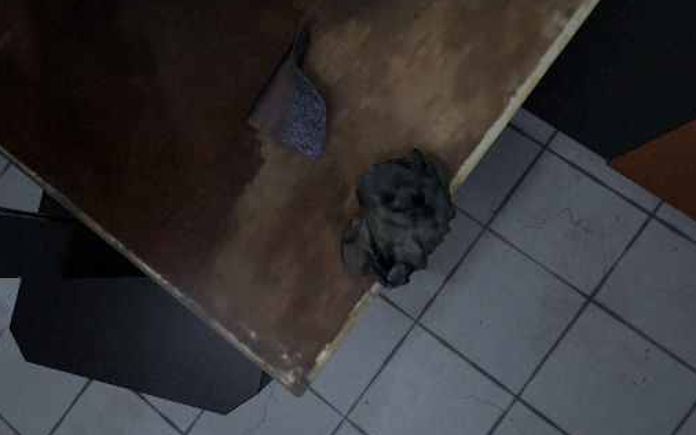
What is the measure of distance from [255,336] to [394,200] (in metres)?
0.21

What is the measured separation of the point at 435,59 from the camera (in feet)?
1.62

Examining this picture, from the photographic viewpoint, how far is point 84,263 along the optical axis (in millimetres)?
628

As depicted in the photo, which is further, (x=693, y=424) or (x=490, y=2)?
(x=693, y=424)

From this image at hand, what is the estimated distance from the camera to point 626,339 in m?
1.08

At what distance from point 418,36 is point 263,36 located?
0.18 meters

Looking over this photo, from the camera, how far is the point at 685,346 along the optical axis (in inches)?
42.17

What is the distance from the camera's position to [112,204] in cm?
50.6

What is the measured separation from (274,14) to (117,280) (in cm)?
71.2

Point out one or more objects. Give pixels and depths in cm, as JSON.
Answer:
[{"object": "curled grey sandpaper", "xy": [292, 119], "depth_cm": 49.4}]

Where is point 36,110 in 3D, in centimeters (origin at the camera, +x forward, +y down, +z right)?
(52.9, -13.3, -39.2)

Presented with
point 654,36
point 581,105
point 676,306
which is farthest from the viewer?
point 676,306

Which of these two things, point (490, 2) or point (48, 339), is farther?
point (48, 339)

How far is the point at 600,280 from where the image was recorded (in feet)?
3.62

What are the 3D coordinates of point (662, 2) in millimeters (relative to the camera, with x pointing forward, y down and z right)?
(668, -312, 454)

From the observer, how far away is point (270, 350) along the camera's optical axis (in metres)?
0.47

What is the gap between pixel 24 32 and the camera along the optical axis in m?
0.54

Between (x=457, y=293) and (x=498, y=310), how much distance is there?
108 millimetres
